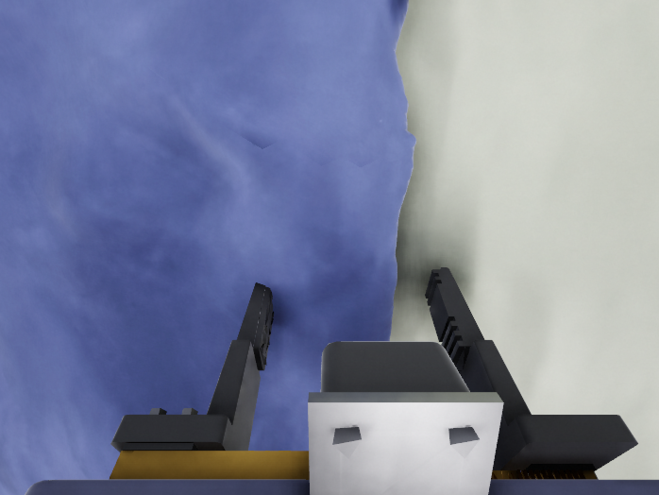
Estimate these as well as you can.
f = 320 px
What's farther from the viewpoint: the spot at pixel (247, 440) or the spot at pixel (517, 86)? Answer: the spot at pixel (517, 86)
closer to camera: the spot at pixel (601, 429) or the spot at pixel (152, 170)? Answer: the spot at pixel (601, 429)
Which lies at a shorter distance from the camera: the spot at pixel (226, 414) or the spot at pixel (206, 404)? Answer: the spot at pixel (226, 414)
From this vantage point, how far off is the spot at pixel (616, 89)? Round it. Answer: 12 centimetres
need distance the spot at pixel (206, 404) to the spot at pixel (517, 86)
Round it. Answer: 19 centimetres
